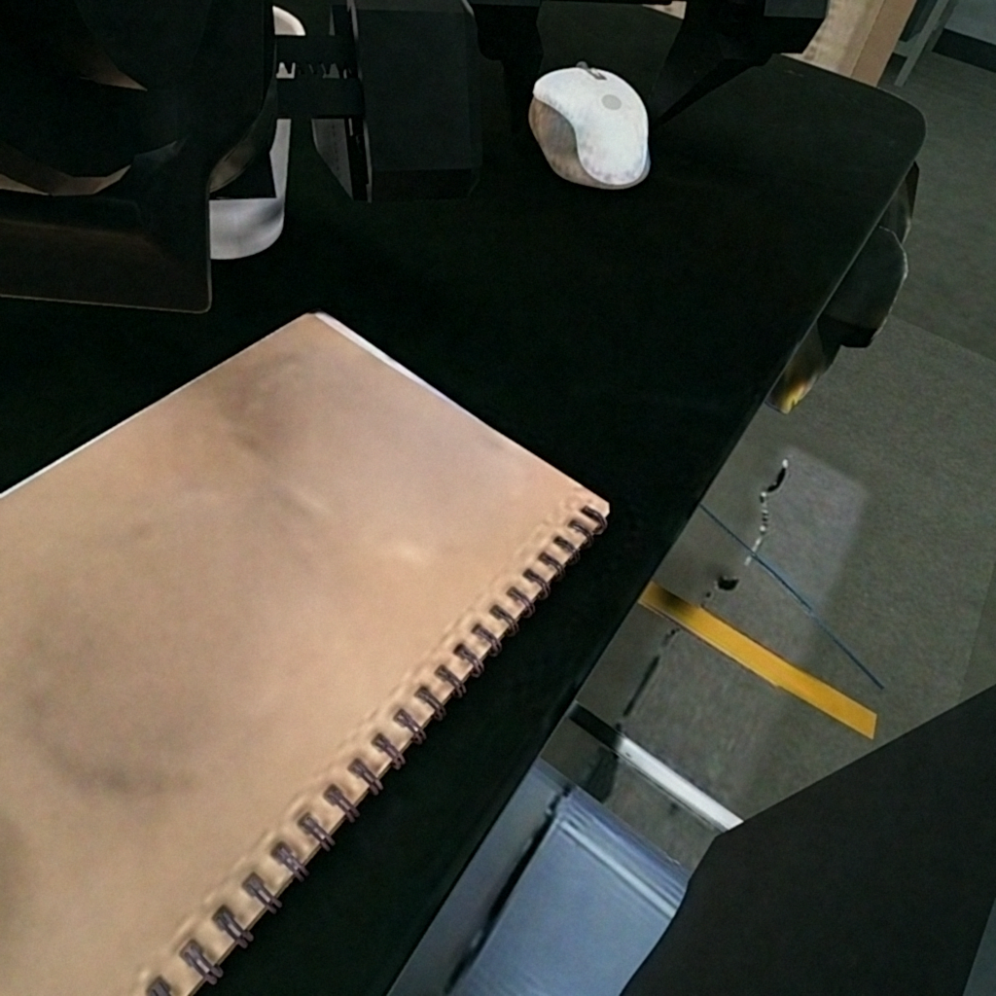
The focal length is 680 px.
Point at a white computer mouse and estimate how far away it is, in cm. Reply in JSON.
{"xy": [584, 104], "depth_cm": 35.8}
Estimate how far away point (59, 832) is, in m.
0.158
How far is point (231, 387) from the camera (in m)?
0.246
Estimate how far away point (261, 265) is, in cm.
30.3
